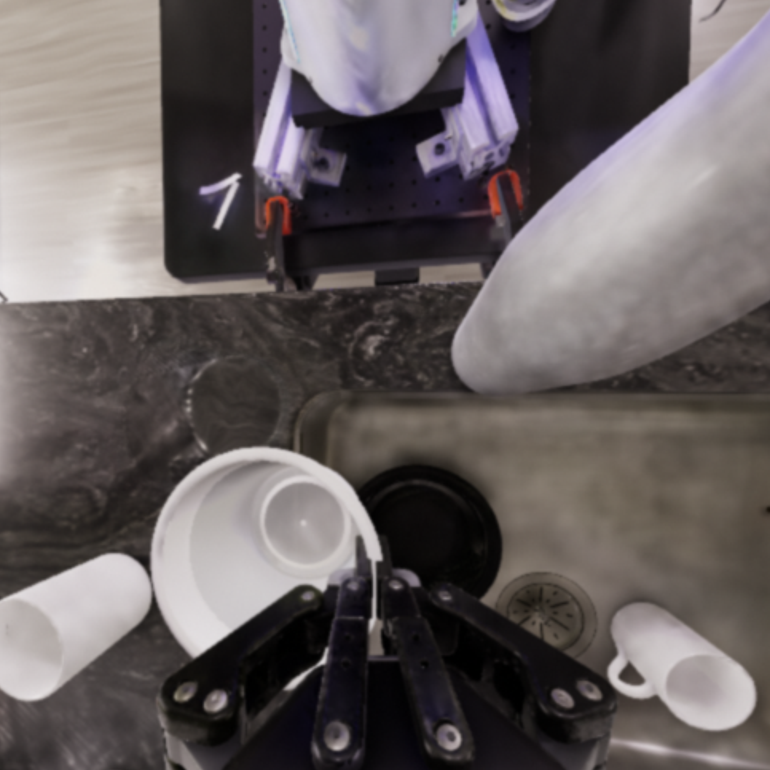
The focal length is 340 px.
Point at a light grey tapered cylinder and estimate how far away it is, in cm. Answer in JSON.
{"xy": [726, 147], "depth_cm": 5.2}
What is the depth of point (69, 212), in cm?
133.6
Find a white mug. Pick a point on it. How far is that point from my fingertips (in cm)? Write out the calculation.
Where the fingertips would meet: at (370, 554), depth ~ 18.0 cm
White mug: at (78, 628), depth ~ 25.1 cm
Ahead = object depth - fingertip depth = 25.1 - 18.0 = 7.1 cm
Right of the fingertips ~ -21.3 cm
Down from the fingertips ~ 8.5 cm
Distance = sqrt(ahead**2 + right**2 + down**2) = sqrt(7.1**2 + (-21.3)**2 + 8.5**2) = 24.0 cm
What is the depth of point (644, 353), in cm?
9.8
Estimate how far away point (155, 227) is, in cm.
126.9
